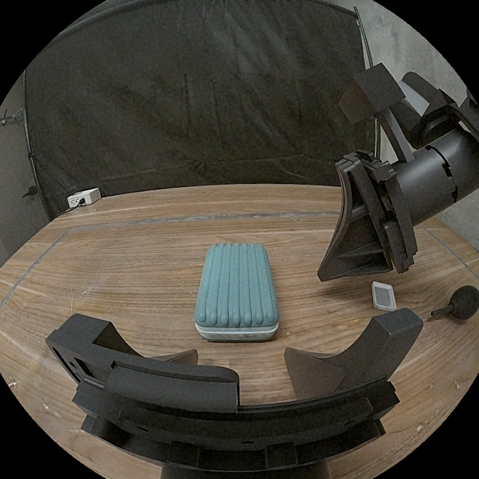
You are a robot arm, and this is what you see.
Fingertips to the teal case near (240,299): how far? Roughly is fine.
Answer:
Approx. 5 centimeters.
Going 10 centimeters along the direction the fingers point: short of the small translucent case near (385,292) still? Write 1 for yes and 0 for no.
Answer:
0
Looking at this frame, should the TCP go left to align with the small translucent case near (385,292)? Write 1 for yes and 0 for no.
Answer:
0
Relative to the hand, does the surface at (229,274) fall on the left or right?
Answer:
Left.
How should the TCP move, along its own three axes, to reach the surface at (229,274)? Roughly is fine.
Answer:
1 centimeter left, 4 centimeters up, 7 centimeters forward.
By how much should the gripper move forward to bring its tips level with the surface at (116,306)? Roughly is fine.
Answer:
Approx. 6 centimeters.
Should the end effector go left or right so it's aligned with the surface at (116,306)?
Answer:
Left.
